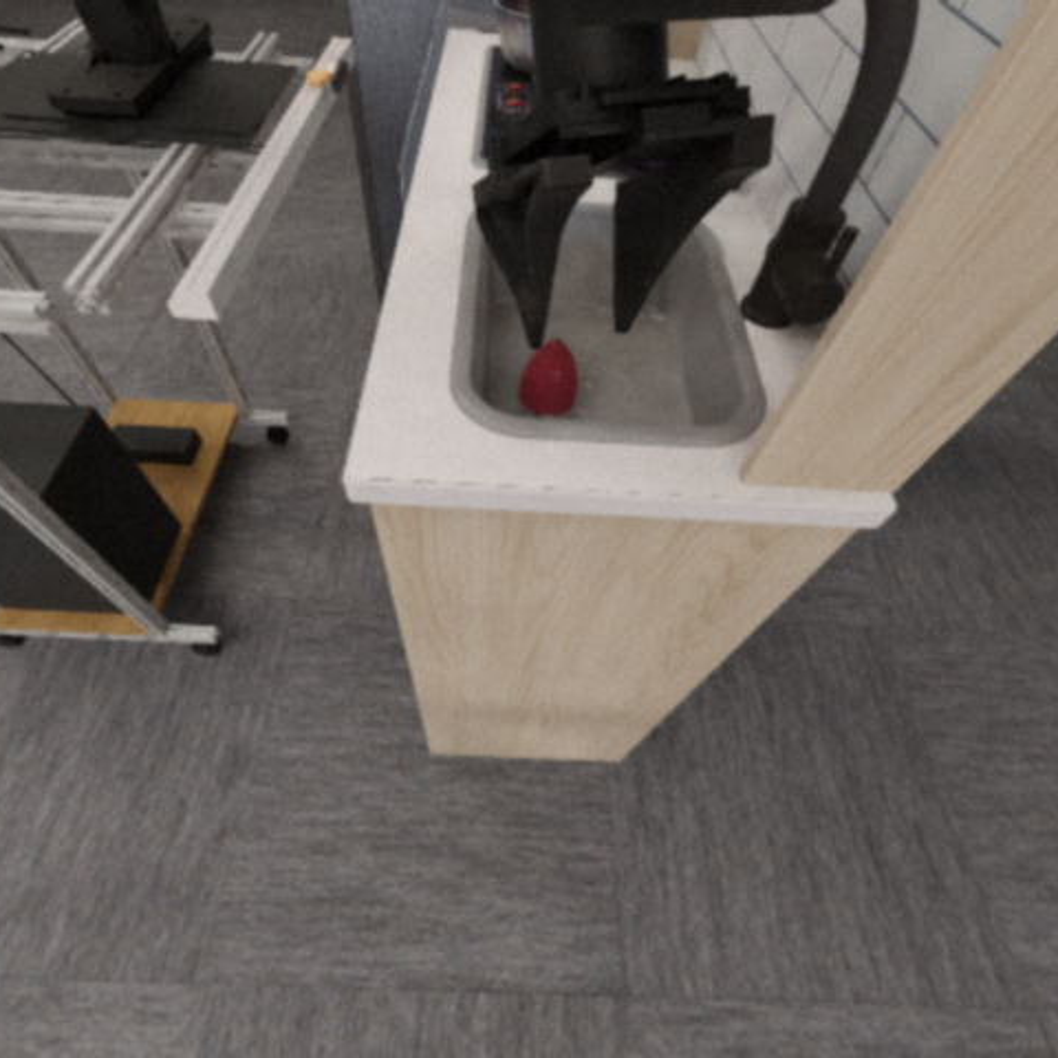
Nearer to camera: the dark red toy, or the black faucet?
(A) the dark red toy (B) the black faucet
B
open gripper how much for the dark red toy?
(A) 3.9cm (B) 8.4cm (C) 1.8cm
A
How far are the black faucet seen at (823,292) and the dark red toy seen at (545,378) from each other?
(A) 16.6cm (B) 9.1cm
A
